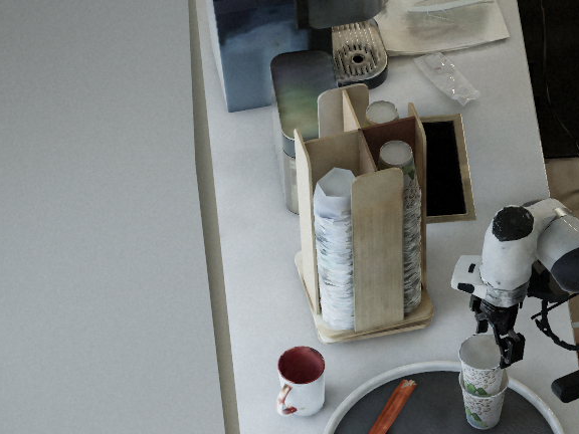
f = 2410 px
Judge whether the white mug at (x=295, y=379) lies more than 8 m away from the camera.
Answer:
no
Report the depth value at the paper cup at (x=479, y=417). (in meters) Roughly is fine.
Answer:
4.3 m
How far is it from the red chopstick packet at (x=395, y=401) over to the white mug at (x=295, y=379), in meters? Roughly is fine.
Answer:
0.2 m
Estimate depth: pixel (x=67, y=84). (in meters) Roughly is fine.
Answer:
2.5 m
